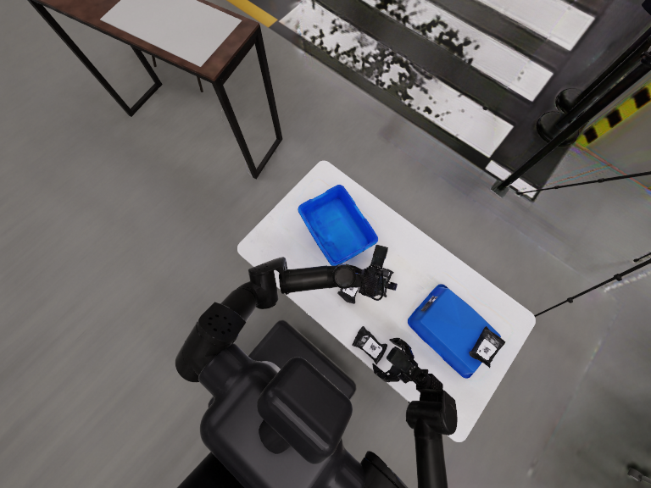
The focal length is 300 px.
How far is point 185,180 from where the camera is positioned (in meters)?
2.242

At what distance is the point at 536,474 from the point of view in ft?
5.698

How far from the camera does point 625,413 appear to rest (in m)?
1.841

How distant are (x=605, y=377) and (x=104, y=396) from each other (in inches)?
124.02

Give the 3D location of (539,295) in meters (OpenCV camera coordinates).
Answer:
(1.479, 0.354, 2.044)

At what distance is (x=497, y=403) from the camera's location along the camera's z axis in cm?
184.1

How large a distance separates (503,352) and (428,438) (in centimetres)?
62.4

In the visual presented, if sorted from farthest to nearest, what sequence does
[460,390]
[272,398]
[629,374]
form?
[629,374]
[460,390]
[272,398]

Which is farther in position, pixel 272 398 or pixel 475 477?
pixel 475 477

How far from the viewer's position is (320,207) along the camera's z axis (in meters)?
1.381

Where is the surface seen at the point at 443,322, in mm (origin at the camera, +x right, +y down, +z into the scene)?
(465, 308, 1163)

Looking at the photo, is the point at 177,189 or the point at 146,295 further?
the point at 177,189

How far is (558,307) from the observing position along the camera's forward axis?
6.630ft

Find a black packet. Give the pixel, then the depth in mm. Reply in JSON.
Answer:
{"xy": [370, 342], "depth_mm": 1175}

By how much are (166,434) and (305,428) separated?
1793 mm

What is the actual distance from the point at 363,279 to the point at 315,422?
51.6 centimetres

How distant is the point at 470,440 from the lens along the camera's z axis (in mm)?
1780

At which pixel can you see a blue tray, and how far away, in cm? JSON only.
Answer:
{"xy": [449, 326], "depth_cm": 115.9}

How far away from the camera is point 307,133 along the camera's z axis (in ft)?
7.830
